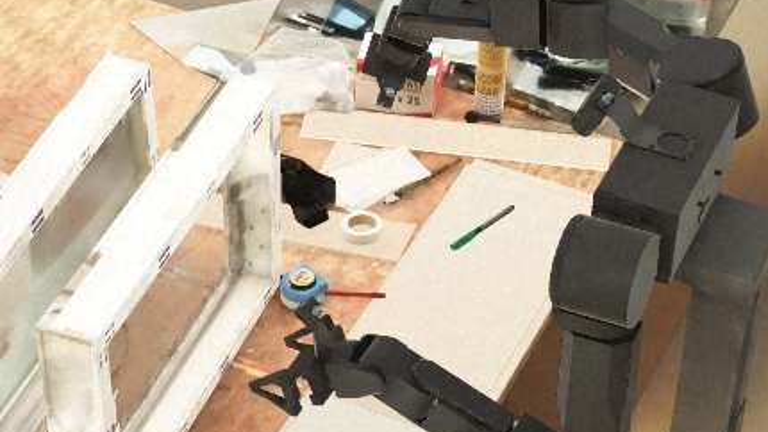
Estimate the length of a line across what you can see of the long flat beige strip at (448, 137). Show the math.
Real size ~ 49.9 cm
Edge pixels: (303, 121), (610, 155)
Apparent size = sqrt((610 - 303)**2 + (155 - 121)**2) = 309 px
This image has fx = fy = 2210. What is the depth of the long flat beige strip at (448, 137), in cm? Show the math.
Depth = focal length * real size / apparent size = 2210 * 49.9 / 309 = 356.9 cm
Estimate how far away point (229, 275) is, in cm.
326.9
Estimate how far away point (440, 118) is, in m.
3.62
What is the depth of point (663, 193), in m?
2.75
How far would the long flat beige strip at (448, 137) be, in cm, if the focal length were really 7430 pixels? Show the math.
Depth = focal length * real size / apparent size = 7430 * 49.9 / 309 = 1199.9 cm
